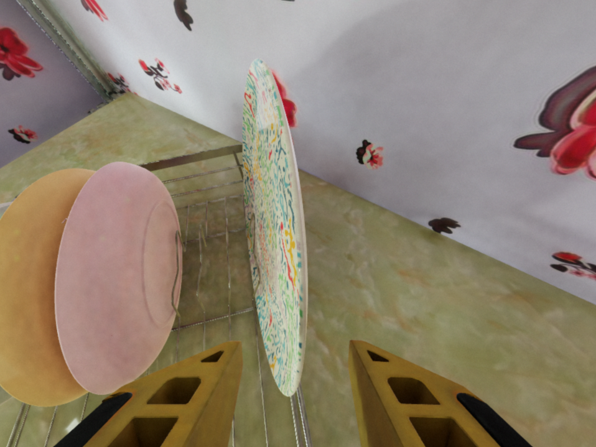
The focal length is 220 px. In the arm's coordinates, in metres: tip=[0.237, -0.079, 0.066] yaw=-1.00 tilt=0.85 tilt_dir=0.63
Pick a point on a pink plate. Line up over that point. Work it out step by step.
Pink plate: at (92, 268)
Where the gripper would land: (298, 348)
Gap right in the picture ≈ -0.125 m
Gap up in the picture ≈ 0.039 m
Picture right, in the arm's axes = (cos(yaw), sin(yaw)) = (cos(-1.00), sin(-1.00)) = (0.540, -0.841)
Picture up, in the arm's axes = (-sin(yaw), cos(yaw)) = (0.841, 0.540)
Move = gap right · picture right + gap up · picture up = -0.125 · (0.540, -0.841) + 0.039 · (0.841, 0.540) = (-0.035, 0.126) m
New position = tip + move = (0.237, -0.079) + (-0.035, 0.126) = (0.202, 0.047) m
Length of the move = √((-0.035)² + 0.126²) = 0.131 m
Lined up to begin with (within 0.02 m)? 0.131 ≥ 0.02, so no
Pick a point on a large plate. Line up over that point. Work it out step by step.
Large plate: at (287, 271)
Where the gripper would land: (298, 348)
Gap right in the picture ≈ -0.008 m
Gap up in the picture ≈ 0.040 m
Picture right, in the arm's axes = (cos(yaw), sin(yaw)) = (cos(-1.00), sin(-1.00)) = (0.540, -0.841)
Picture up, in the arm's axes = (-sin(yaw), cos(yaw)) = (0.841, 0.540)
Move = gap right · picture right + gap up · picture up = -0.008 · (0.540, -0.841) + 0.040 · (0.841, 0.540) = (0.029, 0.028) m
New position = tip + move = (0.237, -0.079) + (0.029, 0.028) = (0.266, -0.051) m
Length of the move = √(0.029² + 0.028²) = 0.040 m
Lined up to begin with (within 0.02 m)? 0.040 ≥ 0.02, so no
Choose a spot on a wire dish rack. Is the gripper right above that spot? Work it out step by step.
Wire dish rack: at (185, 326)
Where the gripper would land: (298, 348)
Gap right in the picture ≈ -0.141 m
Gap up in the picture ≈ 0.017 m
Picture right, in the arm's axes = (cos(yaw), sin(yaw)) = (cos(-1.00), sin(-1.00)) = (0.540, -0.841)
Picture up, in the arm's axes = (-sin(yaw), cos(yaw)) = (0.841, 0.540)
Move = gap right · picture right + gap up · picture up = -0.141 · (0.540, -0.841) + 0.017 · (0.841, 0.540) = (-0.062, 0.128) m
New position = tip + move = (0.237, -0.079) + (-0.062, 0.128) = (0.175, 0.049) m
Length of the move = √((-0.062)² + 0.128²) = 0.142 m
Lined up (within 0.02 m)? 0.142 ≥ 0.02, so no
